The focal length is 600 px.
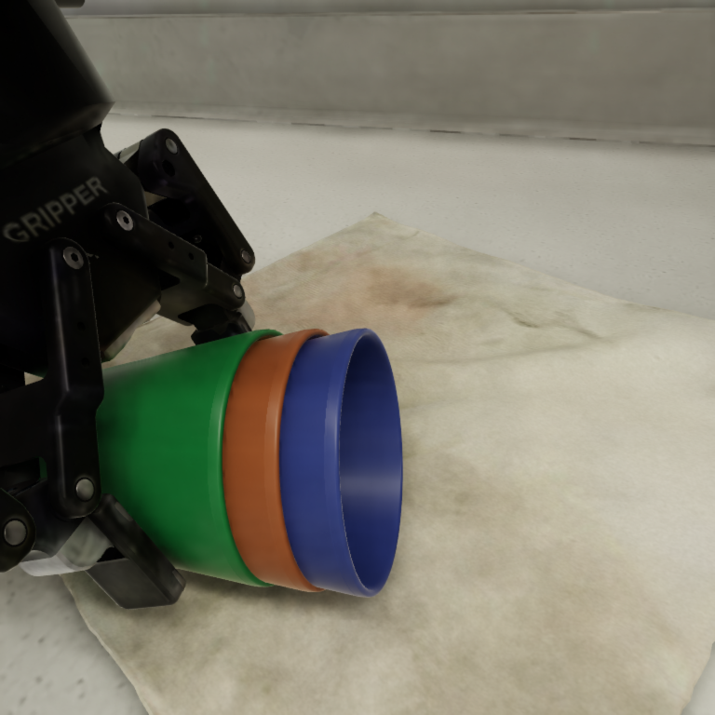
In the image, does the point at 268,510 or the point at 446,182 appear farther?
the point at 446,182

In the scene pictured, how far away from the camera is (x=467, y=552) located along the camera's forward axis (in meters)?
0.199

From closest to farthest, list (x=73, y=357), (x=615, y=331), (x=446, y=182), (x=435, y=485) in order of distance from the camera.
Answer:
(x=73, y=357), (x=435, y=485), (x=615, y=331), (x=446, y=182)

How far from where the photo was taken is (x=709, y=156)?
49.7 centimetres

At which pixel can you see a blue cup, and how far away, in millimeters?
(358, 523), 206 millimeters

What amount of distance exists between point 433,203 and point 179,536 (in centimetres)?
34.9

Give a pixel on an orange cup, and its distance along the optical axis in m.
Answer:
[271,560], 0.155 m

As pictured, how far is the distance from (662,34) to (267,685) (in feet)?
1.822

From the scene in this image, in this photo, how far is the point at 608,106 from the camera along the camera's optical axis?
1.763 feet

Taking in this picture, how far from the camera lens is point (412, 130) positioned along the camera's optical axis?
23.69 inches

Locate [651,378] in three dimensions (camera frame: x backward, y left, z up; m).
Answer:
(-0.268, -0.131, -0.009)

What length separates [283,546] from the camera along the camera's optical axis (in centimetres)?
15.0

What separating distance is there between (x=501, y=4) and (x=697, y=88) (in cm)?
18.4

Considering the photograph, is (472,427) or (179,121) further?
(179,121)

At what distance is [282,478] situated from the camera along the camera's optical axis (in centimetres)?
14.8

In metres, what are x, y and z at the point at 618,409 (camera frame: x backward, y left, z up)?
(-0.255, -0.111, -0.022)

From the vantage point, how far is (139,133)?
2.130 feet

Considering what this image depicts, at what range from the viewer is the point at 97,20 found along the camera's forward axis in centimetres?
67.3

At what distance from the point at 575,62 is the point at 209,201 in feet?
1.445
